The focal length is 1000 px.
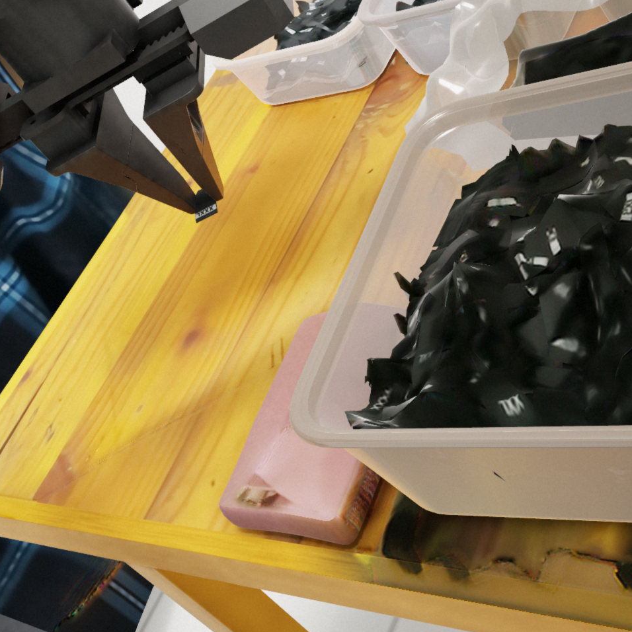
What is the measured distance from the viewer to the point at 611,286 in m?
0.343

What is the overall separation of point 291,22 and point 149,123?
0.971ft

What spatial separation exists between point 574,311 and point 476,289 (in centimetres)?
3.6

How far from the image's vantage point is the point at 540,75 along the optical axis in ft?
1.581

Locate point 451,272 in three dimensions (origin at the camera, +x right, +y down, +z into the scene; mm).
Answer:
(51, -16, 381)

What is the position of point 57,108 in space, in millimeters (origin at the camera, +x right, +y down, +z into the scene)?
(-114, -92, 443)

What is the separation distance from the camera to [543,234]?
1.216 ft

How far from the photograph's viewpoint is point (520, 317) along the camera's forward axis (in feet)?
1.196

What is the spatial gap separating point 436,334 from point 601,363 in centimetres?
6.1

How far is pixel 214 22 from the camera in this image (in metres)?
0.406

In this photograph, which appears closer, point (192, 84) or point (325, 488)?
point (325, 488)

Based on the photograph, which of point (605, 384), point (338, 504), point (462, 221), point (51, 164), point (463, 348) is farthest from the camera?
point (51, 164)

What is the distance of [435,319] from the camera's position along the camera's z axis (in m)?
0.373

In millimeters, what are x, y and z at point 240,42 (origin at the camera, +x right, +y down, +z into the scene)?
(-31, -113, 413)

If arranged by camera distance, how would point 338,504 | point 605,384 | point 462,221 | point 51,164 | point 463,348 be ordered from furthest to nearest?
point 51,164 > point 462,221 > point 338,504 > point 463,348 > point 605,384

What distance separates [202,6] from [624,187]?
0.597ft

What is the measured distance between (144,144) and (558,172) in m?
0.198

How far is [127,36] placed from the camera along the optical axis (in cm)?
42.8

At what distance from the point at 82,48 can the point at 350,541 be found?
0.750 feet

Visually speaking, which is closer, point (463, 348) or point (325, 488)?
point (463, 348)

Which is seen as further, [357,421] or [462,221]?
[462,221]

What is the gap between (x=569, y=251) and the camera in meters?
0.366

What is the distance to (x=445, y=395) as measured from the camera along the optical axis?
351mm
